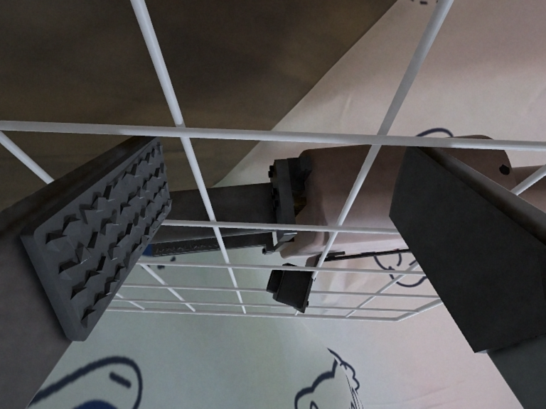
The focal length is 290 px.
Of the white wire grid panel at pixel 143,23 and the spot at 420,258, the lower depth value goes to the white wire grid panel at pixel 143,23.
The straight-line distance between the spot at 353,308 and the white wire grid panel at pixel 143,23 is 24.2 cm.
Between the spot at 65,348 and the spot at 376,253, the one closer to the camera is the spot at 65,348.
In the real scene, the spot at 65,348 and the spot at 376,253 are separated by 19.6 cm, point to point.
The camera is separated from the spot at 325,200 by 12.5 cm.
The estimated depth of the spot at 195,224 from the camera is 11.2 cm.
